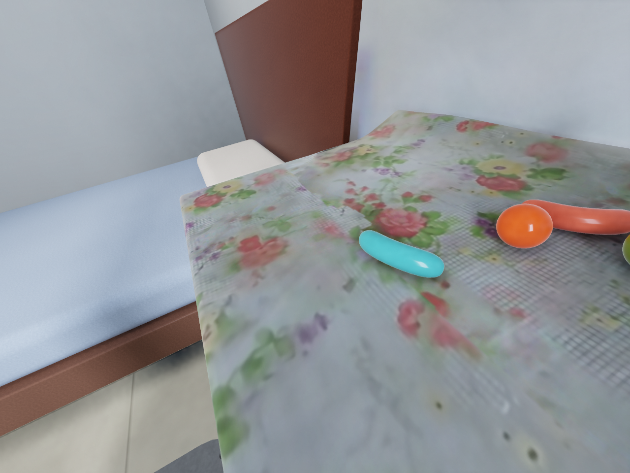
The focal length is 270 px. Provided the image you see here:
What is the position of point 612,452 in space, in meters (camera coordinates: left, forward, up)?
(-0.119, 0.106, -0.086)

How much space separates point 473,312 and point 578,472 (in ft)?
0.25

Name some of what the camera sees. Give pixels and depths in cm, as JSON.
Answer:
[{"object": "orange ball", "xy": [531, 224], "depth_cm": 18.1}]

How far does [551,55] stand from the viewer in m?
0.31

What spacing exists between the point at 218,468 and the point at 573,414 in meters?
0.46

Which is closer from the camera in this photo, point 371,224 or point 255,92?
point 371,224

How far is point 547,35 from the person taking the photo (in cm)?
30.9

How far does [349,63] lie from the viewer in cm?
54.5

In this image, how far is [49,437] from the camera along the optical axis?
2.794 feet

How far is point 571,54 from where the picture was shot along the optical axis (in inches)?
11.72

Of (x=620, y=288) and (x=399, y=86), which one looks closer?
(x=620, y=288)

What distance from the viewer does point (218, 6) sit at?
1.45m

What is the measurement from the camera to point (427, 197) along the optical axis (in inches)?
10.96

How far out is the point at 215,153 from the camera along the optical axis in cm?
131.5

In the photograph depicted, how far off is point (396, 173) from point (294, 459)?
0.989ft

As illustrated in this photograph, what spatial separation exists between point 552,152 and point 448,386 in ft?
1.02

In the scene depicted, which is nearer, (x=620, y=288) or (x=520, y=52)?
(x=620, y=288)

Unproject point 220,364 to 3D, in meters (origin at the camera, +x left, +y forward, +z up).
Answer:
(0.058, 0.162, -0.078)
